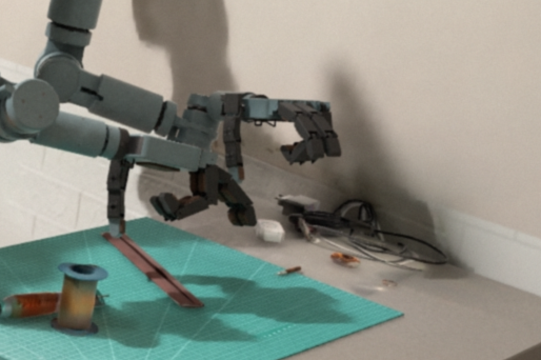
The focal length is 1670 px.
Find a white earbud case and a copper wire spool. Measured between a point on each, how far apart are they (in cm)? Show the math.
White earbud case: at (264, 226), depth ~ 249.8 cm
Copper wire spool: at (73, 316), depth ~ 199.1 cm
Gap in the image plane ~ 24.4 cm
Depth gap = 249.8 - 199.1 = 50.7 cm
Straight-line distance = sqrt(gap in the image plane**2 + depth gap**2) = sqrt(24.4**2 + 50.7**2) = 56.3 cm
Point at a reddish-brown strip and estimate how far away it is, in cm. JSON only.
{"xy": [179, 291], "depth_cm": 219.1}
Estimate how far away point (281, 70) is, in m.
2.739
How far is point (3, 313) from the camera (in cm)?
198.3
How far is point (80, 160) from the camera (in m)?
2.997
